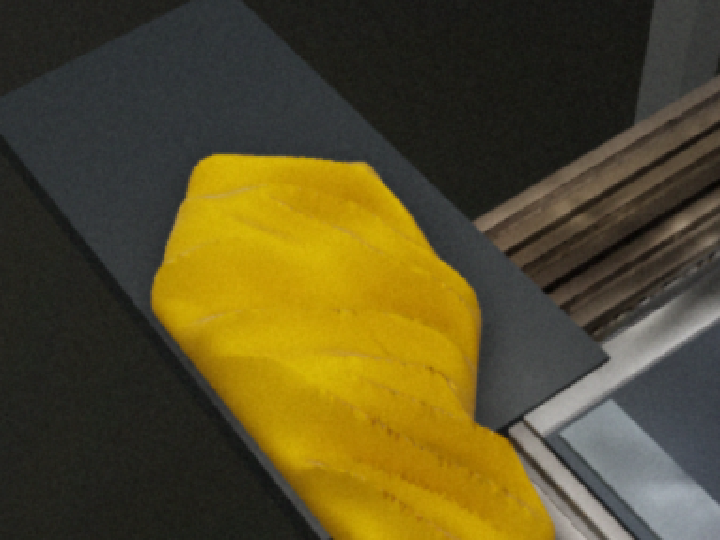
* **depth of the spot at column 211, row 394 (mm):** 783
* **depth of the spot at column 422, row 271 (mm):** 763
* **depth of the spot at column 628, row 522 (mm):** 733
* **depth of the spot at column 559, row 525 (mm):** 736
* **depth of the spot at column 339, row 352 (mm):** 735
